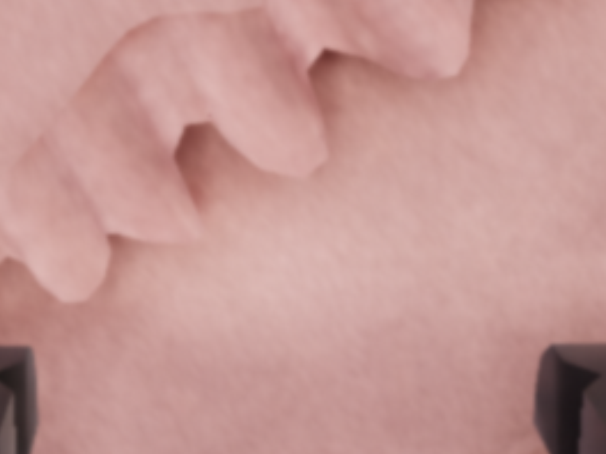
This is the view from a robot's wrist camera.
Question: How far back from the lens is the spot at x=301, y=170?
a: 25 mm
b: 52 mm
c: 108 mm
Answer: c

Question: From where this photo was taken, how far away is the spot at x=203, y=129?
a: 67 mm
b: 113 mm
c: 39 mm
Answer: b

Question: How much distance separates the camera from the spot at x=508, y=37?
a: 57 mm
b: 212 mm
c: 30 mm
d: 110 mm
Answer: d

